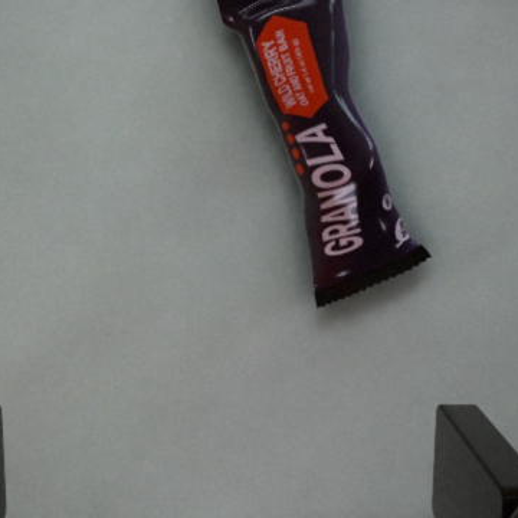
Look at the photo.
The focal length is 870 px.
With respect to the fingers, the purple snack bar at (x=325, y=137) is located on the right.
The camera depth at the purple snack bar is 334mm.
For alignment with the point at (x=337, y=245), the direction of travel is right.
The gripper-frame move from the fingertips to the point at (x=32, y=491) is 92mm left, 122mm down and 239mm forward.
